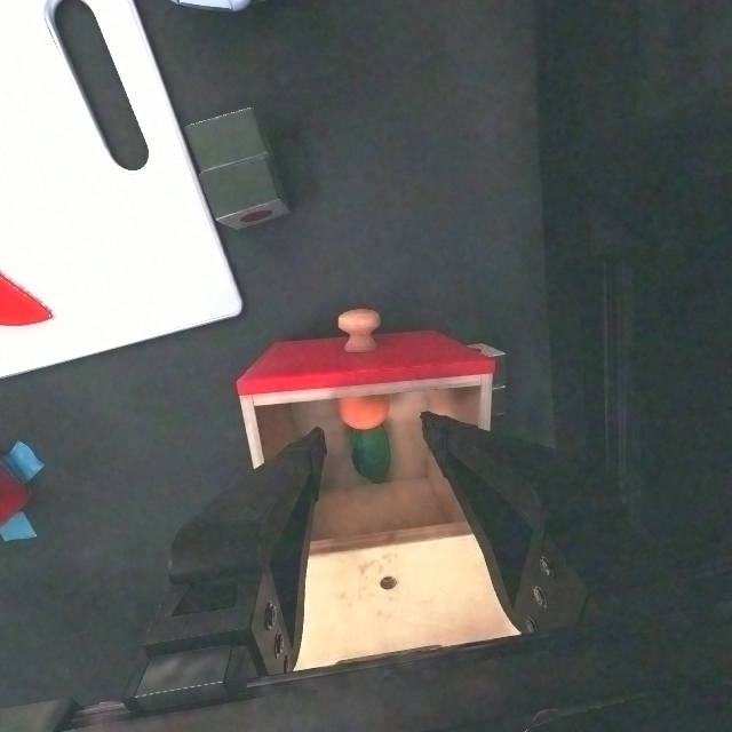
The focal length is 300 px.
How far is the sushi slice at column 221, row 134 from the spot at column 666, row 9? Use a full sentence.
Measured point to point, the sushi slice at column 221, row 134 and the spot at column 666, row 9 are 0.219m apart.
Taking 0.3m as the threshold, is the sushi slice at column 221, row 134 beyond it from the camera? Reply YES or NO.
NO.
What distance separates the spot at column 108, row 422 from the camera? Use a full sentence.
The camera is separated from the spot at column 108, row 422 by 0.223m.
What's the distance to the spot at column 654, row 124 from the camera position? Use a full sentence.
From the viewpoint of this photo, the spot at column 654, row 124 is 0.159m away.
